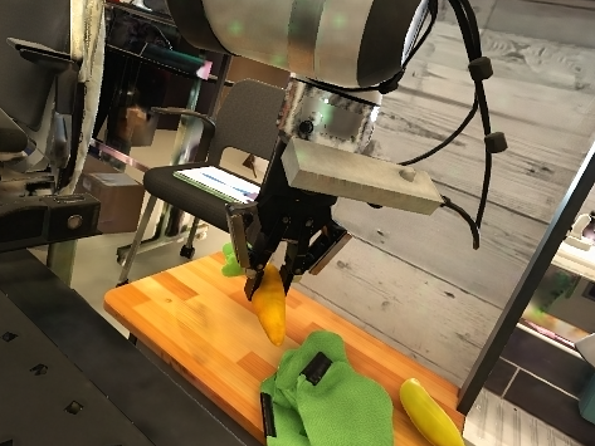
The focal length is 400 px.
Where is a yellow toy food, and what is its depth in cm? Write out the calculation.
Position in the image: (430, 413)
Edge pixels: (423, 435), (447, 415)
Apparent size = sqrt((447 - 423)^2 + (435 - 415)^2) = 31 px
Real size ≈ 3.1 cm
Distance from the camera = focal length * real size / apparent size = 400 * 3.1 / 31 = 40.0 cm
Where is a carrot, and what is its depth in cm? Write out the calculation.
Position in the image: (272, 322)
Edge pixels: (252, 304), (285, 304)
Apparent size = 285 - 252 = 33 px
Real size ≈ 3.3 cm
Distance from the camera = focal length * real size / apparent size = 400 * 3.3 / 33 = 40.0 cm
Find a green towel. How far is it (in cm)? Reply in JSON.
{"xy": [302, 406], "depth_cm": 37.0}
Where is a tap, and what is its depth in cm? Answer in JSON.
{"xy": [594, 348], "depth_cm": 37.6}
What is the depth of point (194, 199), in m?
1.153
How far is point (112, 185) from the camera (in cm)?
170.0
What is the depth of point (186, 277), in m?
0.554
